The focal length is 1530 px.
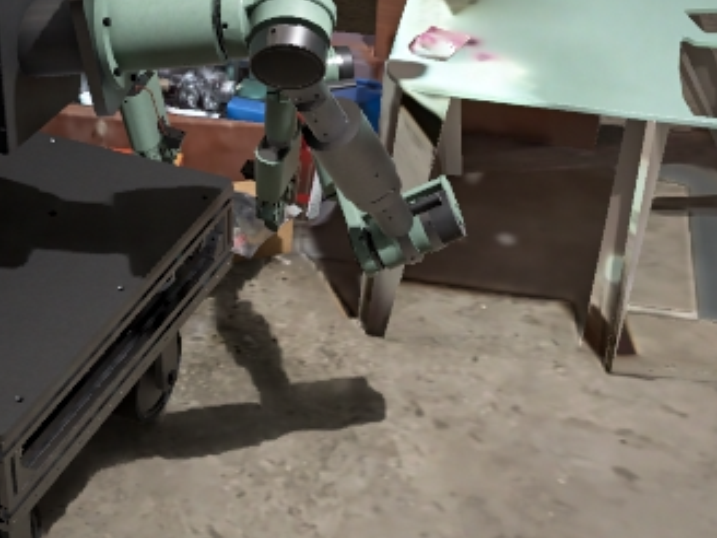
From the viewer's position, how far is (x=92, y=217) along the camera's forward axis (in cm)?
193.1

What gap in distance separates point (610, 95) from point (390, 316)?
0.48 meters

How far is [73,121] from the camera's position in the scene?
8.635 ft

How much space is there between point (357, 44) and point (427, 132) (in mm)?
798

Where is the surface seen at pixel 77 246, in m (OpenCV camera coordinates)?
(-0.345, -0.028, 1.876)

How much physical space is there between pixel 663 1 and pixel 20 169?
3.428 feet

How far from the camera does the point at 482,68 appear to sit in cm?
218.4

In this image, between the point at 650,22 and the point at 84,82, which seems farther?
the point at 84,82

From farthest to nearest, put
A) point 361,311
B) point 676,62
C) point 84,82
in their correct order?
point 84,82
point 361,311
point 676,62

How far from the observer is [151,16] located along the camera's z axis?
164.0 centimetres

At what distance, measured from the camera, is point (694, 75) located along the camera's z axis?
255.1cm

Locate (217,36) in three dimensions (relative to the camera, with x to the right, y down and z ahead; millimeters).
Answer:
(-152, -250, 1646)

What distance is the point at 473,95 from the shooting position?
212.2 cm

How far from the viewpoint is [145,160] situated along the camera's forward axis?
6.743ft

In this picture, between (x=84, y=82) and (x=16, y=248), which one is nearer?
(x=16, y=248)

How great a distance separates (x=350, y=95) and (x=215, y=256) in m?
0.85

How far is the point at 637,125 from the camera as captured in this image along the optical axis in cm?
217.1
